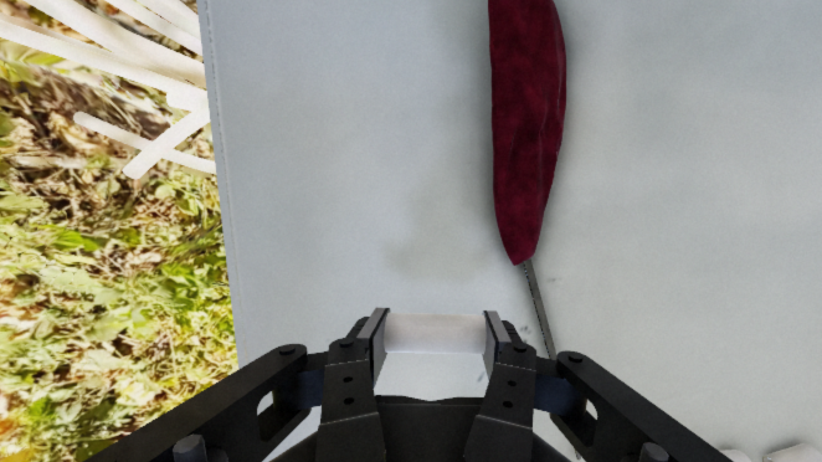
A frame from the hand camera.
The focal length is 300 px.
1. distance from camera to the cloth-wrapped hacksaw blade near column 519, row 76?
15.6 cm
2. Horizontal alignment with the cloth-wrapped hacksaw blade requires moving which way, left or right?
right
